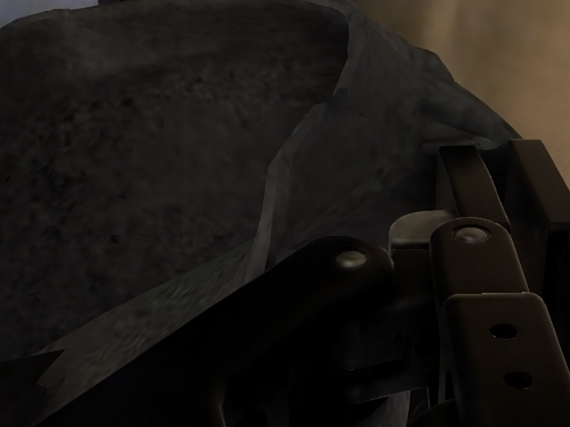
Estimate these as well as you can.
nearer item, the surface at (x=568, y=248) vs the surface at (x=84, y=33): surface at (x=568, y=248)
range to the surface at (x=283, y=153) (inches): 5.1
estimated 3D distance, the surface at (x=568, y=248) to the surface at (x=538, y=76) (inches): 3.8
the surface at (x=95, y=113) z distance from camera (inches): 8.0
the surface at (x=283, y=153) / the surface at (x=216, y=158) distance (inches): 3.0
